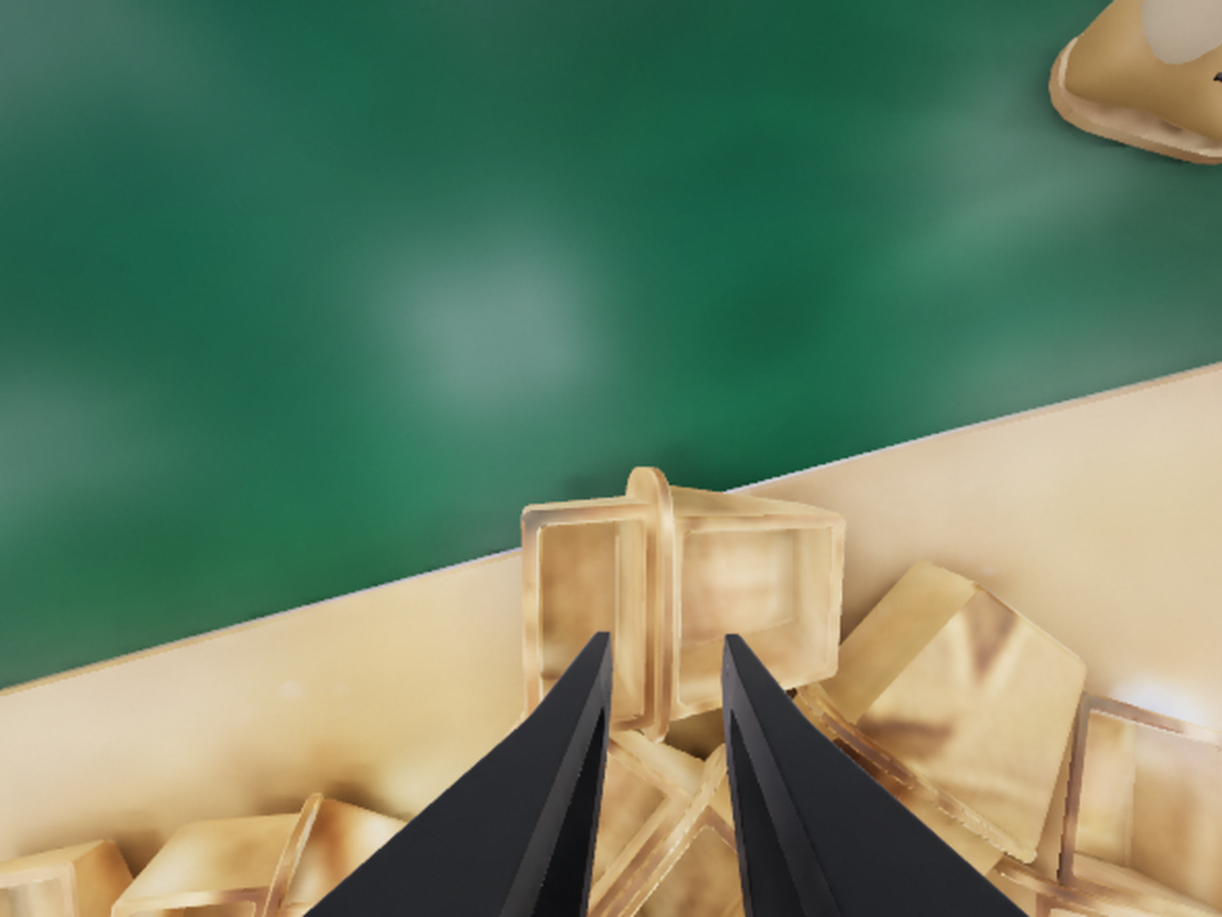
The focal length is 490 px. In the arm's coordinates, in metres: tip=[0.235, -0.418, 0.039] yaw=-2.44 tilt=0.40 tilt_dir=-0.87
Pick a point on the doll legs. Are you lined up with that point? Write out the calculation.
Doll legs: pixel (1130, 77)
Spot straight below the gripper: (666, 633)
Offset right in the picture ≈ 0.125 m
Offset up in the picture ≈ 0.148 m
Picture right, in the arm's axes = (cos(yaw), sin(yaw)) = (cos(-2.44), sin(-2.44)) = (-0.764, -0.645)
Picture up, in the arm's axes = (-sin(yaw), cos(yaw)) = (0.645, -0.764)
Move = offset right × picture right + offset up × picture up = 0.125 × (-0.764, -0.645) + 0.148 × (0.645, -0.764) = (0.000, -0.194) m
Goal = tip + move = (0.235, -0.418) + (0.000, -0.194) = (0.235, -0.612) m
Distance to move = √(0.000² + (-0.194)²) = 0.194 m
Lined up (within 0.02 m)? 0.194 ≥ 0.02, so no
